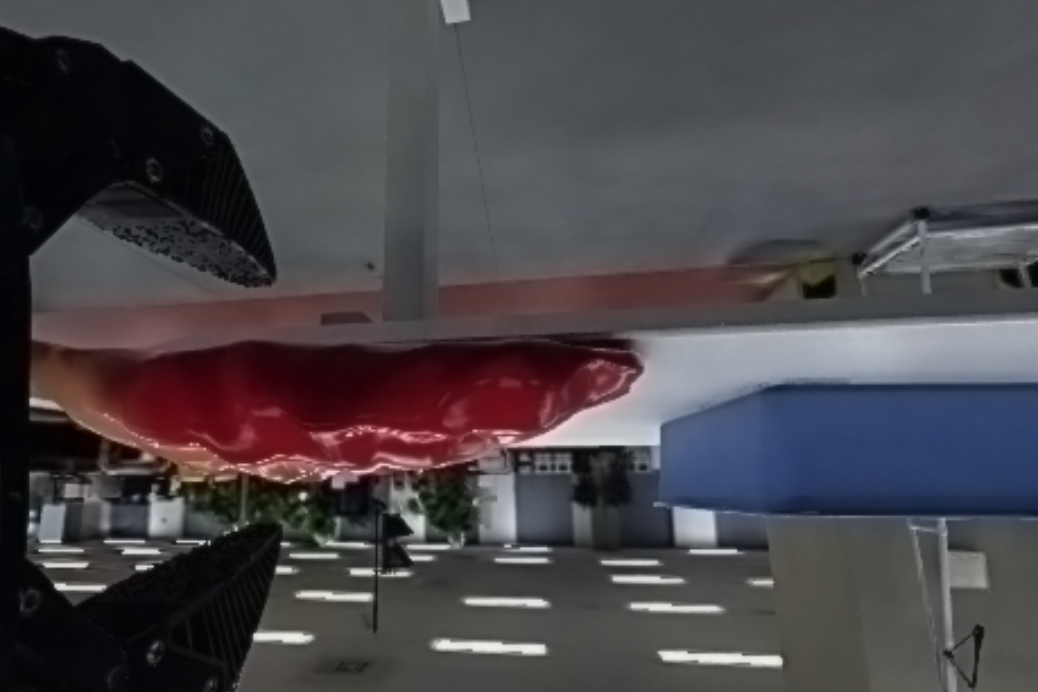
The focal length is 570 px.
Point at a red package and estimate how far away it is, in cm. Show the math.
Location: (283, 424)
Edge pixels: (66, 411), (578, 411)
Size in the image = 578 - 66 = 512 px
Actual size: about 19.5 cm
Depth = focal length * actual size / size in the image = 570 * 19.5 / 512 = 21.7 cm
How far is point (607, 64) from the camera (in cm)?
117.8
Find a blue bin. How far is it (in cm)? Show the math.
Location: (917, 462)
Edge pixels: (982, 382), (982, 517)
Size in the image = 517 - 382 = 135 px
Actual size: about 7.2 cm
Depth = focal length * actual size / size in the image = 570 * 7.2 / 135 = 30.4 cm
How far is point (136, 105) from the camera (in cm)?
11.5
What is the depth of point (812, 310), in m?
0.23
